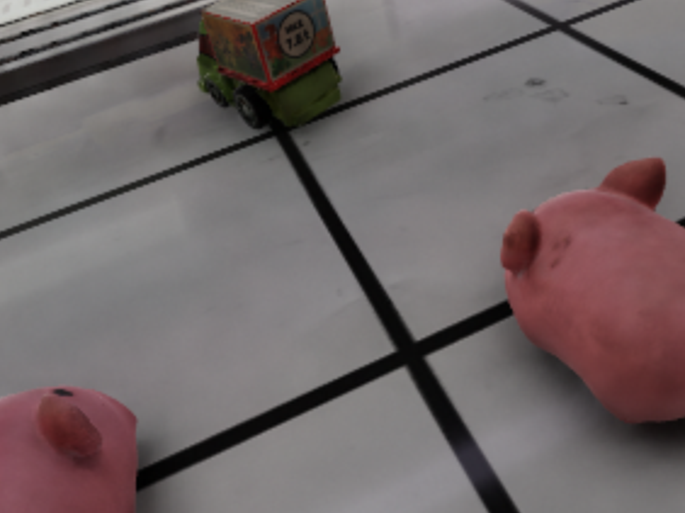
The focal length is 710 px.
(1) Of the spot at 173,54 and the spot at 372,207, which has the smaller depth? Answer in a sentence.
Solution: Of the spot at 173,54 and the spot at 372,207, nearest the camera position is the spot at 372,207.
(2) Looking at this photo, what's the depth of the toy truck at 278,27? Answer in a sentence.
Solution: From where the picture was taken, the toy truck at 278,27 is about 19.2 cm away.
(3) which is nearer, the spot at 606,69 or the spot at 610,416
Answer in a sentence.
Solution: Weighing the spot at 606,69 against the spot at 610,416 for camera distance, the nearer is the spot at 610,416.
